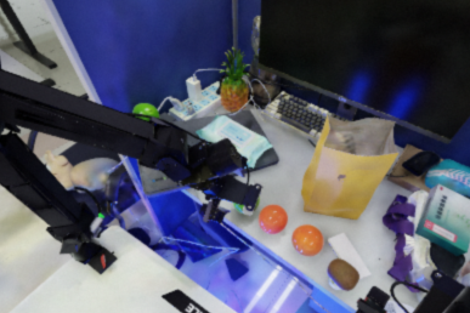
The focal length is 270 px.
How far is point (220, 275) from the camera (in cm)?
139.9
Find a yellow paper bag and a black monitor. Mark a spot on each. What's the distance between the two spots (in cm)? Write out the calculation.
Yellow paper bag: pixel (343, 161), depth ≈ 54.9 cm
Black monitor: pixel (403, 27), depth ≈ 60.9 cm
Gap across the image ≈ 34.5 cm
Depth gap = 60.9 − 54.9 = 6.0 cm
Total distance = √(gap across the image² + depth gap²) = √(34.5² + 6.0²) = 35.0 cm
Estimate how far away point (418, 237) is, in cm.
66.3
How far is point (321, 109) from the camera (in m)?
0.966
